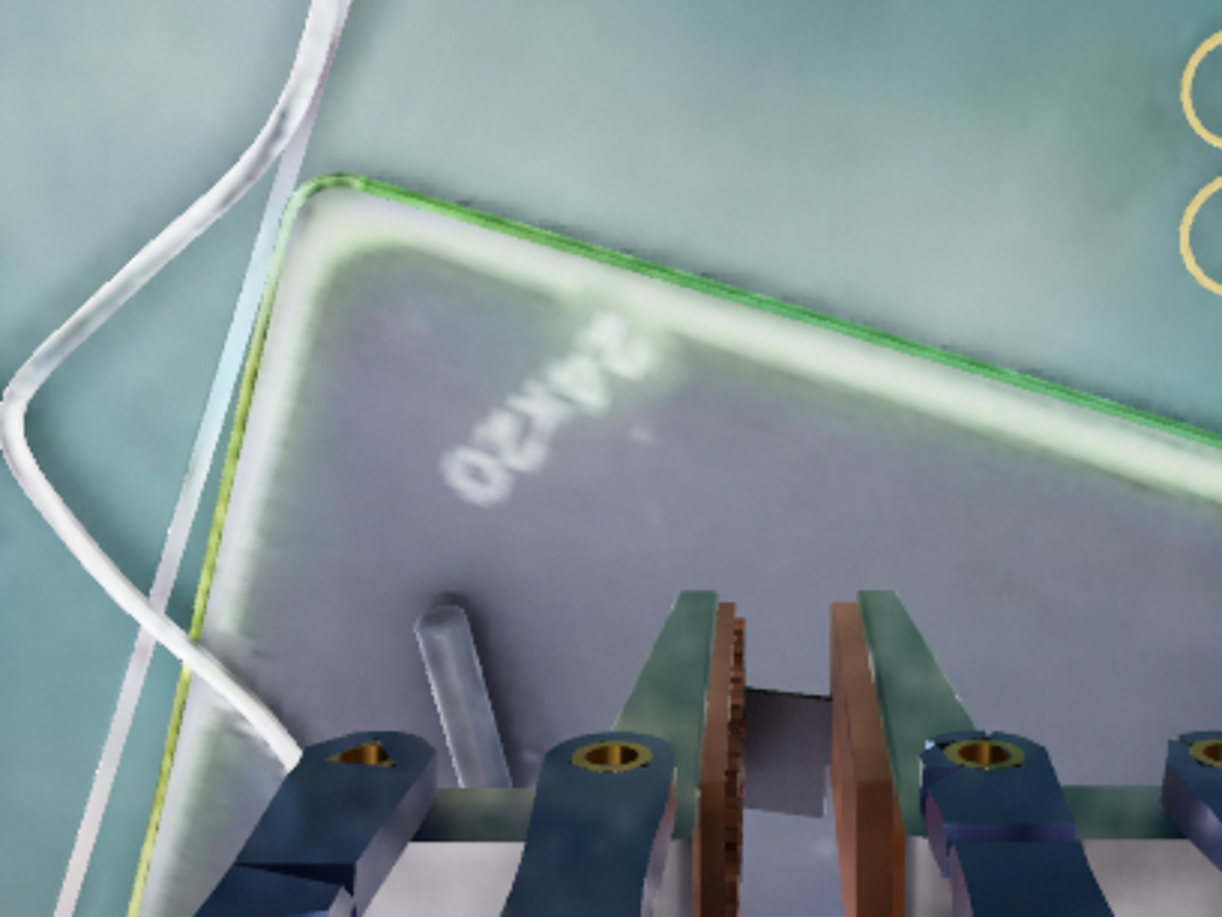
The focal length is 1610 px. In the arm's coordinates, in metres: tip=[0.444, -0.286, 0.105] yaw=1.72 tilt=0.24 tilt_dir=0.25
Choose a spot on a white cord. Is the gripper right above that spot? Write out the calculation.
White cord: pixel (61, 522)
Where the gripper would land: (767, 391)
Offset right in the picture ≈ -0.115 m
Offset up in the picture ≈ -0.021 m
Picture right, in the arm's axes = (cos(yaw), sin(yaw)) = (cos(1.72), sin(1.72)) = (-0.149, 0.989)
Picture up, in the arm's axes = (-sin(yaw), cos(yaw)) = (-0.989, -0.149)
Move = offset right * picture right + offset up * picture up = -0.115 * (-0.149, 0.989) + (-0.021) * (-0.989, -0.149) = (0.038, -0.111) m
New position = tip + move = (0.444, -0.286) + (0.038, -0.111) = (0.482, -0.397) m
Length of the move = sqrt(0.038^2 + (-0.111)^2) = 0.117 m
Lined up (within 0.02 m)? 0.117 >= 0.02, so no
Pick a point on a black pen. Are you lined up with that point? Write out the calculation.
Black pen: pixel (462, 729)
Where the gripper would land: (767, 391)
Offset right in the picture ≈ -0.052 m
Offset up in the picture ≈ -0.059 m
Picture right, in the arm's axes = (cos(yaw), sin(yaw)) = (cos(1.72), sin(1.72)) = (-0.149, 0.989)
Picture up, in the arm's axes = (-sin(yaw), cos(yaw)) = (-0.989, -0.149)
Move = offset right * picture right + offset up * picture up = -0.052 * (-0.149, 0.989) + (-0.059) * (-0.989, -0.149) = (0.066, -0.043) m
New position = tip + move = (0.444, -0.286) + (0.066, -0.043) = (0.510, -0.329) m
Length of the move = sqrt(0.066^2 + (-0.043)^2) = 0.079 m
Lined up (within 0.02 m)? 0.079 >= 0.02, so no
